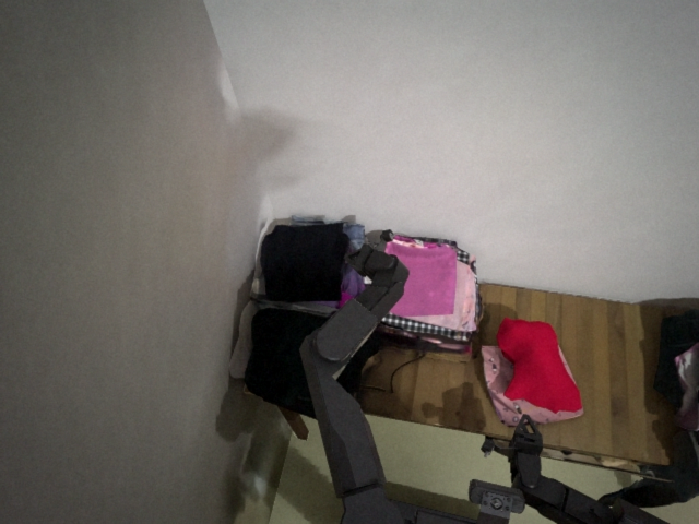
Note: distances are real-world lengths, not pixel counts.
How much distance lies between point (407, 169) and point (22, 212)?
0.936 metres

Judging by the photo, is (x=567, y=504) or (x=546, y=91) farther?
(x=567, y=504)

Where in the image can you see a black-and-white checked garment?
(399,320)

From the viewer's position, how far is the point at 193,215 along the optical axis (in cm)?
120.1

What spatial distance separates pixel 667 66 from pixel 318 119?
742 millimetres

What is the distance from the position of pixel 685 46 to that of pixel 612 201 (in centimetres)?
46.1

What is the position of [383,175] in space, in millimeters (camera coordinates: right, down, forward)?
(92, -233, 1471)

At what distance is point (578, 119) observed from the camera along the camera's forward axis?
3.867 ft

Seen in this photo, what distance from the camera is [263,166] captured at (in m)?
1.543

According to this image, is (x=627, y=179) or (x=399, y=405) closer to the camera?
(x=627, y=179)

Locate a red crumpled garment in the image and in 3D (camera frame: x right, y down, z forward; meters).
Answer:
(534, 366), at (0.510, 0.287, 1.509)

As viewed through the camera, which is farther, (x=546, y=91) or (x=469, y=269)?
(x=469, y=269)

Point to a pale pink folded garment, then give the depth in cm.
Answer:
[466, 321], 154.6 cm

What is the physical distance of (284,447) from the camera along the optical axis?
91.08 inches

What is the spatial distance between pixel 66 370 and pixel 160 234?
321mm

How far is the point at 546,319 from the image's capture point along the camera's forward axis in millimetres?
1734

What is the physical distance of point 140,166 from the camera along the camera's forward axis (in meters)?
0.972

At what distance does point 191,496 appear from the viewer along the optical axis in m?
1.410

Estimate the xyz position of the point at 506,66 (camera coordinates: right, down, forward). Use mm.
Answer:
(314, -393, 1099)

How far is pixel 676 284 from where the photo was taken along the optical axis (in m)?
1.636
